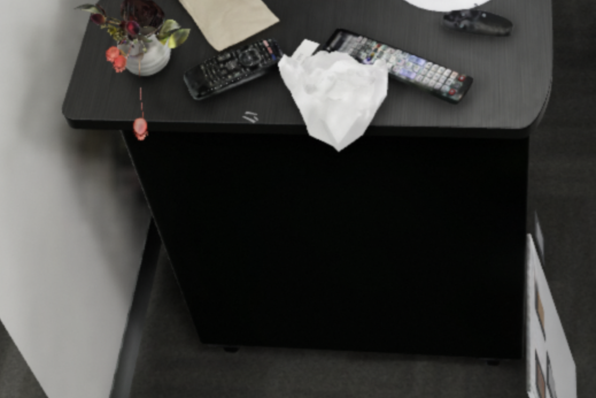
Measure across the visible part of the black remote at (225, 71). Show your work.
Real span ~ 14.4 cm
Edge pixels: (187, 87), (281, 49)
Apparent span = sqrt((281 - 187)**2 + (87 - 49)**2) = 101 px
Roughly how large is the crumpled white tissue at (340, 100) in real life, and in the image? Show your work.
Real span ~ 12.2 cm
Edge pixels: (294, 100), (383, 100)
Apparent span = 383 - 294 = 89 px
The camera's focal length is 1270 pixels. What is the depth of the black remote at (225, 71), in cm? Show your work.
Depth = focal length * real span / apparent span = 1270 * 14.4 / 101 = 181.1 cm
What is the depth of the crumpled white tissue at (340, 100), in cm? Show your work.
Depth = focal length * real span / apparent span = 1270 * 12.2 / 89 = 174.1 cm
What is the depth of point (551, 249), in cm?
255.0
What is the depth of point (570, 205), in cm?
261.2
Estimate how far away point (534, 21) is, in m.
1.814
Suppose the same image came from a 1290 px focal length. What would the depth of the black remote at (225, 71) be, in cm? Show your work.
Depth = focal length * real span / apparent span = 1290 * 14.4 / 101 = 183.9 cm
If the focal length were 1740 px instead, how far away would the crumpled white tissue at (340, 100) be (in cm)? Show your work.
Depth = focal length * real span / apparent span = 1740 * 12.2 / 89 = 238.5 cm
